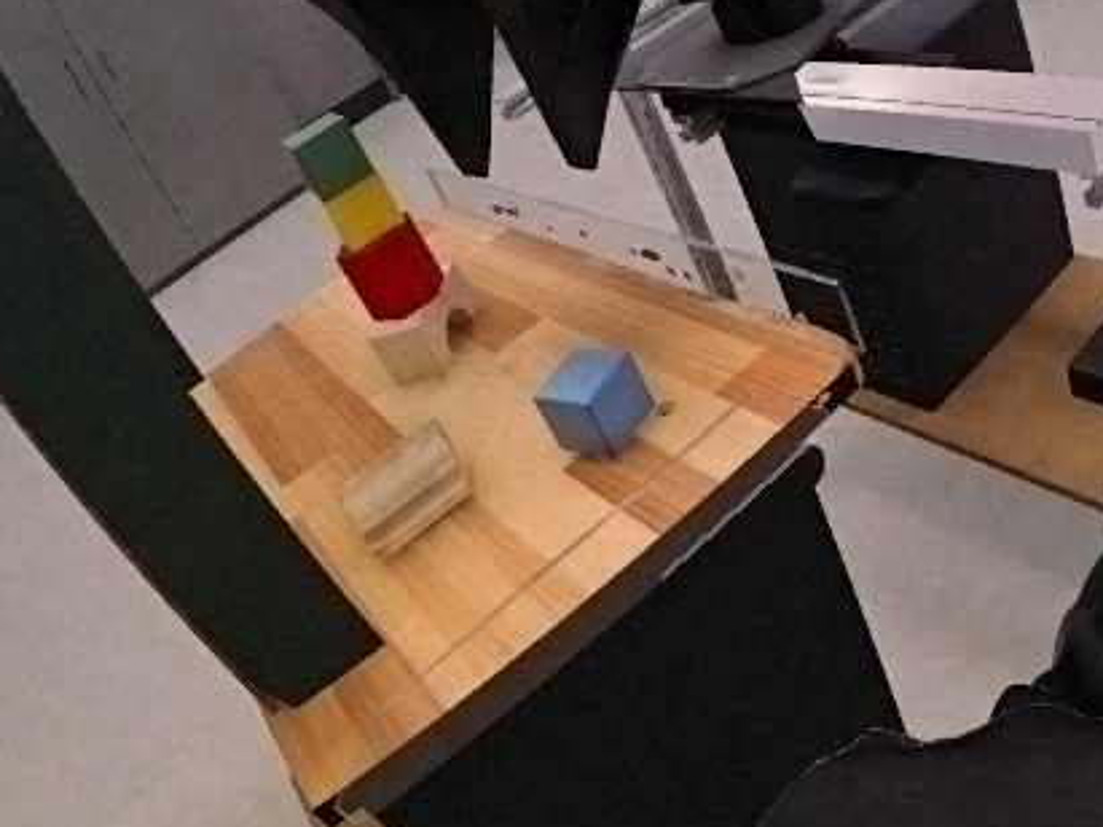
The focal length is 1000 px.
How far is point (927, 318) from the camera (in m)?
0.792
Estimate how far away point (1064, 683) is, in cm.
21.7
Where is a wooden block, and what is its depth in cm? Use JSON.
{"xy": [390, 492], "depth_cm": 37.3}
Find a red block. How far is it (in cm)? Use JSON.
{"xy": [390, 288], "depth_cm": 47.1}
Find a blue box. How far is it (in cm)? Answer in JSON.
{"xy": [589, 390], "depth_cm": 36.0}
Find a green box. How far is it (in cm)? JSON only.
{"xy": [342, 159], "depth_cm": 44.8}
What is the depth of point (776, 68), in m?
0.488
